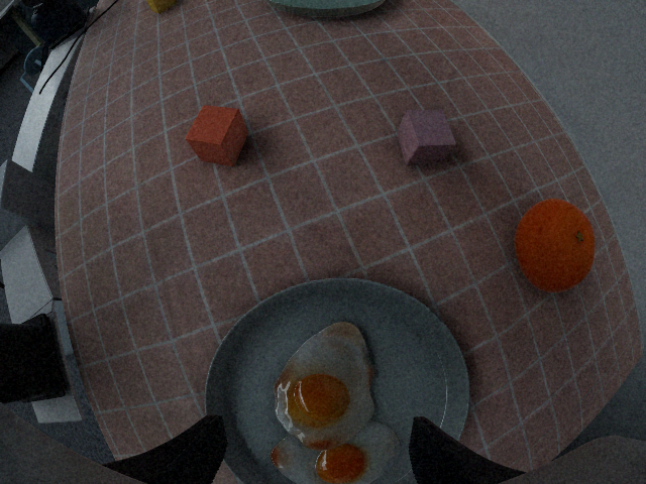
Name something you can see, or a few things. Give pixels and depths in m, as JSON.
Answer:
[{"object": "pink block", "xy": [437, 136], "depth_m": 0.190}, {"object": "orange block", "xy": [225, 129], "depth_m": 0.188}, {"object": "orange fruit", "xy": [551, 231], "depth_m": 0.158}]

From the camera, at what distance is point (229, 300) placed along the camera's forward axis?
0.642 feet

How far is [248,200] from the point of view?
0.213 m

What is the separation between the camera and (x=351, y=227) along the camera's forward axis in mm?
208

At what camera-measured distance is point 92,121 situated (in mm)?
237

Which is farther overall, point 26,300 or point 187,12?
point 187,12

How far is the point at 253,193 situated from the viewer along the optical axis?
214mm

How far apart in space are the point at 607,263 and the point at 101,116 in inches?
23.66

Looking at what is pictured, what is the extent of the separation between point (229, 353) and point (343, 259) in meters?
0.104

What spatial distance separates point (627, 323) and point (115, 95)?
67.0 cm

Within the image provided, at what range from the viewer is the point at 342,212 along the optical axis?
8.31 inches

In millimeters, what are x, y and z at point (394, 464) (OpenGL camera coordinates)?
(53, -166, -162)

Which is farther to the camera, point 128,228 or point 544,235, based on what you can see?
point 128,228

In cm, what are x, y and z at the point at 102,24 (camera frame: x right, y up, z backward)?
(-40.3, 39.8, -29.5)

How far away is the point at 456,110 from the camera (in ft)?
0.774

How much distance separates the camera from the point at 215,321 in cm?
19.2

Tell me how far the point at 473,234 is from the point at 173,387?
26.8 cm

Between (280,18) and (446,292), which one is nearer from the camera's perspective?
(446,292)
